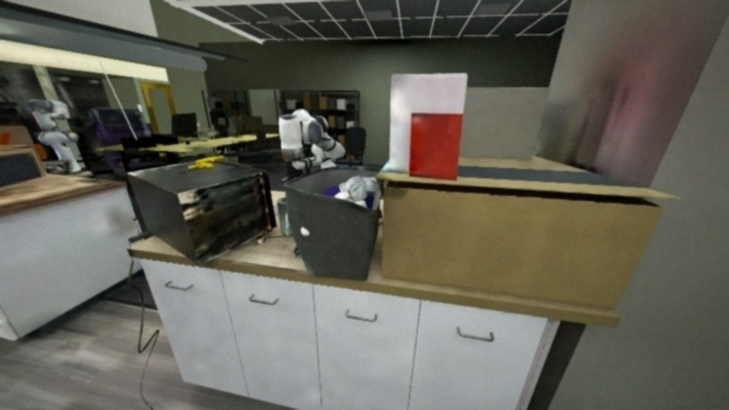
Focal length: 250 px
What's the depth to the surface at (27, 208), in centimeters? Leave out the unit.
144.2
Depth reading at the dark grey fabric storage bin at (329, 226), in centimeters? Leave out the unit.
70.9
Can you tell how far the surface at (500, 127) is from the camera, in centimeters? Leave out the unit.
105.4
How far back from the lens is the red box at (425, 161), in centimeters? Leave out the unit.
68.1
